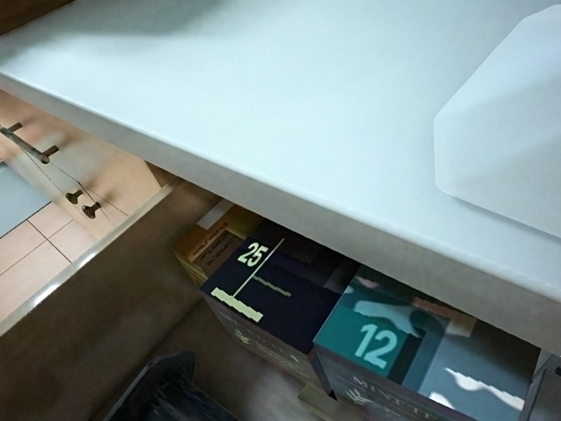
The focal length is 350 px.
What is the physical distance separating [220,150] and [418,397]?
166 mm

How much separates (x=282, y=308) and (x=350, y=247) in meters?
0.095

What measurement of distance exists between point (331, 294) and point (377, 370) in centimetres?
5.8

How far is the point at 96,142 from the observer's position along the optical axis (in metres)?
0.386

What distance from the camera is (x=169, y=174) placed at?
1.127 feet

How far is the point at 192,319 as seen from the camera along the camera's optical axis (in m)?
0.363

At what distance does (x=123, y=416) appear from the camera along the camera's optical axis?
0.803 feet

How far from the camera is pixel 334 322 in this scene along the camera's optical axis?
210 millimetres

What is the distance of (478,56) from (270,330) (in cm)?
20.6

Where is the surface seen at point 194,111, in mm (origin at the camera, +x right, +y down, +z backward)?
(-56, -64, -230)

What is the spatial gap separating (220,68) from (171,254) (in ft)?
0.552

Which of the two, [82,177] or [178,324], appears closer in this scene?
[178,324]

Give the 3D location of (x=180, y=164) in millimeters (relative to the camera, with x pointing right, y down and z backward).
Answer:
(-64, -29, -224)

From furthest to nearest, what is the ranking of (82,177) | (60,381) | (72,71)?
(82,177) > (72,71) > (60,381)

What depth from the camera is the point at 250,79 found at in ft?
0.801

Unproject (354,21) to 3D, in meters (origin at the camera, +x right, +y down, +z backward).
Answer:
(0.058, -0.147, -0.274)

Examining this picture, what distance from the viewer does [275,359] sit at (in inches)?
11.32

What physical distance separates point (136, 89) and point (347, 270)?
0.690 feet

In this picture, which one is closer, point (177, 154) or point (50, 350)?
point (177, 154)

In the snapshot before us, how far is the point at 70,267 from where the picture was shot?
0.264 metres

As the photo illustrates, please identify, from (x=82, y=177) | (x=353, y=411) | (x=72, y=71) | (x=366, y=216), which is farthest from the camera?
(x=82, y=177)

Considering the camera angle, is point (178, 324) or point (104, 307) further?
point (178, 324)

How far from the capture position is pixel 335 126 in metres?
0.186
